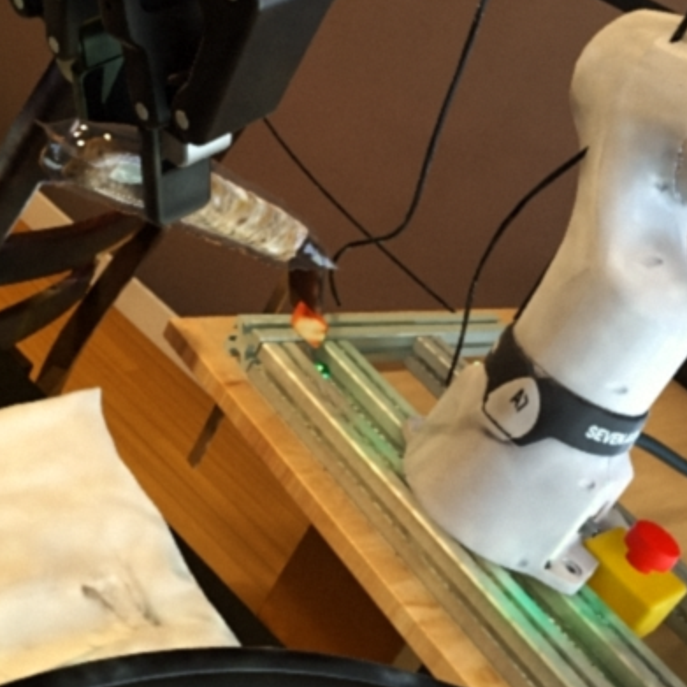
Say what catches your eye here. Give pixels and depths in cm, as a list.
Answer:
- packaged snack stick (252, 218): 32.0 cm

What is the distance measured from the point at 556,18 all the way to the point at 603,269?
1.129 metres

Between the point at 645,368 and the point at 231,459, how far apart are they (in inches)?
56.80

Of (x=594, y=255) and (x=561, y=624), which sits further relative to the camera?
(x=561, y=624)

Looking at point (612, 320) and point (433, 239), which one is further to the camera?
point (433, 239)

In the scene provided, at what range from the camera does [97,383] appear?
77.36 inches

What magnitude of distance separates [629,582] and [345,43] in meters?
1.359

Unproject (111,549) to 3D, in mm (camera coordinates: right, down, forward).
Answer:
(-136, 120, 536)

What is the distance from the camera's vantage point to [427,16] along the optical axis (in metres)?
1.712

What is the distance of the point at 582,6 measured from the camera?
1.566 meters

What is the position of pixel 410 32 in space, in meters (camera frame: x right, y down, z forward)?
(0.130, -0.605, 1.735)

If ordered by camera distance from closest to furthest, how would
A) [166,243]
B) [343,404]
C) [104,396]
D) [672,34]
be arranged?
[672,34], [343,404], [104,396], [166,243]

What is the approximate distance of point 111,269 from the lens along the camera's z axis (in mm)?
1166

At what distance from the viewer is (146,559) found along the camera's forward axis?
54.1 centimetres

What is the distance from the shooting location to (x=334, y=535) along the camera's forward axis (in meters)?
0.702

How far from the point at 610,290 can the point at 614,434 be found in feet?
0.349

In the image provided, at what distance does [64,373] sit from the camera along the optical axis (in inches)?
47.91

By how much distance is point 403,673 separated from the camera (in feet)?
0.605
